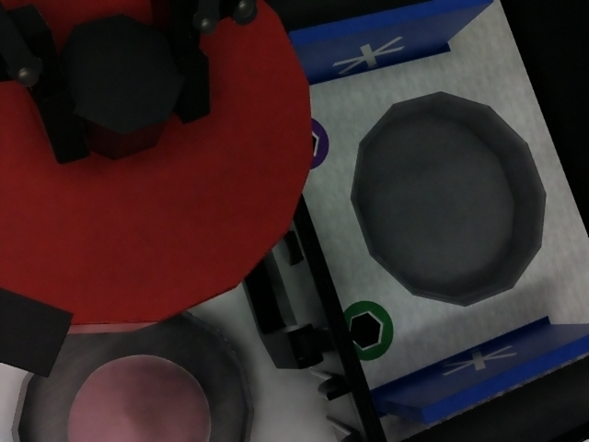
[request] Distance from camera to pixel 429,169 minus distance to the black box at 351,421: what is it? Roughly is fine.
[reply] It's 8cm deeper.
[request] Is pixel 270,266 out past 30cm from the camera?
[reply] Yes.
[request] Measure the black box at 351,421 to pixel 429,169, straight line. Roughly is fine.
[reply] The distance is about 17cm.
